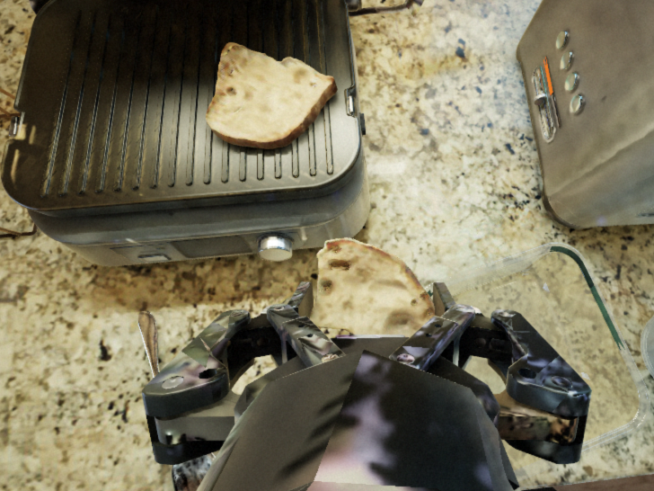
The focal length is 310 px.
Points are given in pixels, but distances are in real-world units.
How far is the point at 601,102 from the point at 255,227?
11.97 inches

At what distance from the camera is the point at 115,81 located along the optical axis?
1.007ft

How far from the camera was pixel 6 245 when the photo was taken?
0.393m

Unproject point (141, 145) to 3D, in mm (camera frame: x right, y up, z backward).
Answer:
(-146, 83, -287)

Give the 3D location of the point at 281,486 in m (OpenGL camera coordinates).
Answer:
(-0.006, -0.035, -0.049)

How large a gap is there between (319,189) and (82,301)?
28.1 centimetres

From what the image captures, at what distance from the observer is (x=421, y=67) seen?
1.227 feet

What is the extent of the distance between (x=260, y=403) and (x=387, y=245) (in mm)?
277

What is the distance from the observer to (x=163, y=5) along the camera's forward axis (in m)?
0.326

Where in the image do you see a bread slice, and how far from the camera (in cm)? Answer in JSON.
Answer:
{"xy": [251, 82], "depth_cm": 27.5}

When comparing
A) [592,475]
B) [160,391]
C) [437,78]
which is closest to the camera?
[160,391]

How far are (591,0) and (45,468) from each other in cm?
63.0

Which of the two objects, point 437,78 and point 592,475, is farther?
point 437,78

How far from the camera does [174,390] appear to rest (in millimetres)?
107

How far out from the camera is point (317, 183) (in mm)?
258

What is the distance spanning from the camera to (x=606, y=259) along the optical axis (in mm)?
296

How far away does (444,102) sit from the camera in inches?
14.18

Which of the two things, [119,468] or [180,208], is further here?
[119,468]
